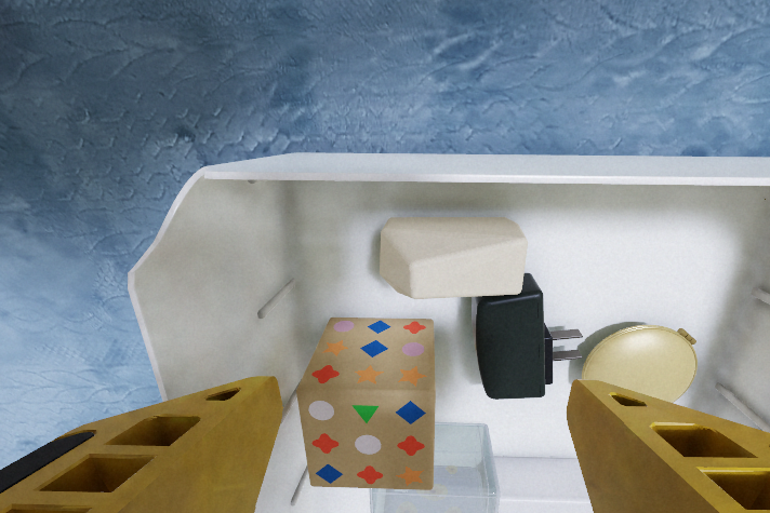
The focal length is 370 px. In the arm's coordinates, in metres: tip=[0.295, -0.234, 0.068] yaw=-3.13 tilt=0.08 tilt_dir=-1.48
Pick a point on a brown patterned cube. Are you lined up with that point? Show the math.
Brown patterned cube: at (374, 420)
Going straight down, the gripper lands at: (423, 297)
Offset right in the image ≈ -0.020 m
Offset up in the image ≈ -0.051 m
Image right, in the arm's axes = (cos(yaw), sin(yaw)) = (cos(-3.13), sin(-3.13)) = (-1.000, -0.012)
Image up, in the arm's axes = (-sin(yaw), cos(yaw)) = (0.012, -1.000)
Move = offset right × image right + offset up × image up = -0.020 × (-1.000, -0.012) + (-0.051) × (0.012, -1.000) = (0.019, 0.051) m
Target = tip + move = (0.295, -0.234) + (0.019, 0.051) = (0.314, -0.183) m
Length of the move = √(0.019² + 0.051²) = 0.054 m
Lined up (within 0.02 m)? 0.054 ≥ 0.02, so no
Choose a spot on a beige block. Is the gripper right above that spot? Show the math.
Beige block: at (403, 262)
Going straight down, the gripper lands at: (423, 297)
Offset right in the image ≈ -0.007 m
Offset up in the image ≈ 0.013 m
Image right, in the arm's axes = (cos(yaw), sin(yaw)) = (cos(-3.13), sin(-3.13)) = (-1.000, -0.012)
Image up, in the arm's axes = (-sin(yaw), cos(yaw)) = (0.012, -1.000)
Move = offset right × image right + offset up × image up = -0.007 × (-1.000, -0.012) + 0.013 × (0.012, -1.000) = (0.007, -0.013) m
Target = tip + move = (0.295, -0.234) + (0.007, -0.013) = (0.302, -0.247) m
Length of the move = √(0.007² + (-0.013)²) = 0.015 m
Lined up (within 0.02 m)? 0.015 < 0.02, so yes
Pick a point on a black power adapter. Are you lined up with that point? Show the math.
Black power adapter: at (515, 359)
Going straight down, the gripper lands at: (423, 297)
Offset right in the image ≈ 0.043 m
Offset up in the image ≈ -0.045 m
Image right, in the arm's axes = (cos(yaw), sin(yaw)) = (cos(-3.13), sin(-3.13)) = (-1.000, -0.012)
Image up, in the arm's axes = (-sin(yaw), cos(yaw)) = (0.012, -1.000)
Move = offset right × image right + offset up × image up = 0.043 × (-1.000, -0.012) + (-0.045) × (0.012, -1.000) = (-0.044, 0.044) m
Target = tip + move = (0.295, -0.234) + (-0.044, 0.044) = (0.251, -0.190) m
Length of the move = √((-0.044)² + 0.044²) = 0.062 m
Lined up (within 0.02 m)? 0.062 ≥ 0.02, so no
